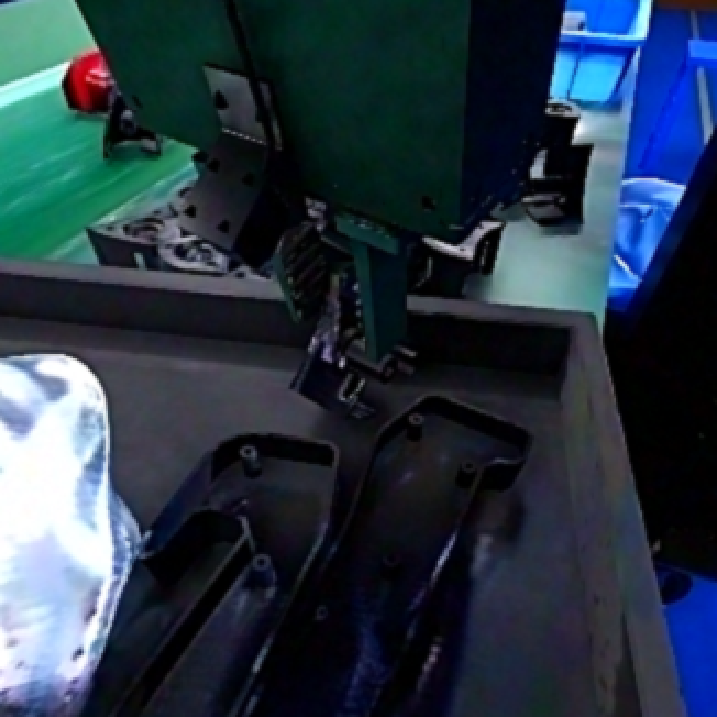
camera to the surface at (621, 282) distance pls
(in m)
roughly 1.308 m
The surface at (144, 322) is further than the surface at (374, 251) by how much in m?
roughly 0.161 m
Any idea how far the surface at (533, 546) is from the surface at (621, 282) in m?
roughly 1.232 m
Of the surface at (478, 188) and the surface at (34, 146), which sits deeper in the scene?
the surface at (34, 146)
the depth at the surface at (328, 383) in m?
roughly 0.268 m
What distance separates the surface at (533, 546) from the camera in m?
roughly 0.230 m
Find the distance between the surface at (374, 251) and the surface at (478, 188). (in m)
roughly 0.059 m
